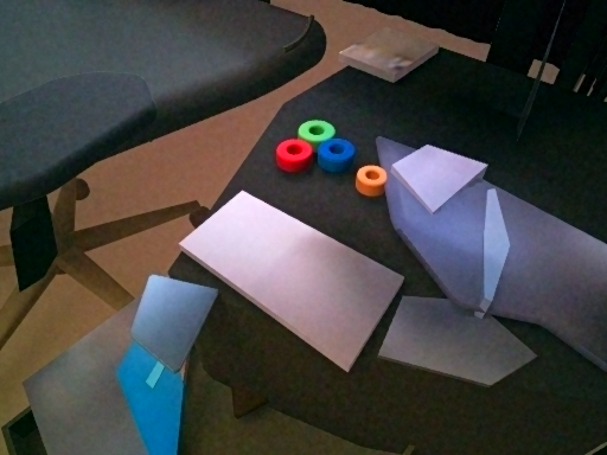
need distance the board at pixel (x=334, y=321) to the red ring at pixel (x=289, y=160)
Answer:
The Euclidean distance from the board at pixel (x=334, y=321) to the red ring at pixel (x=289, y=160) measures 17.0 centimeters.
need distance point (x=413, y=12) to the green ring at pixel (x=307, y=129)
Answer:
The Euclidean distance from point (x=413, y=12) to the green ring at pixel (x=307, y=129) measures 112.7 centimeters.
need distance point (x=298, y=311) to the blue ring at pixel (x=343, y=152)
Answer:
The Euclidean distance from point (x=298, y=311) to the blue ring at pixel (x=343, y=152) measures 18.1 centimeters.
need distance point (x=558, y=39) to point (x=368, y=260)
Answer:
The Euclidean distance from point (x=558, y=39) to point (x=368, y=260) measures 113.4 centimeters.
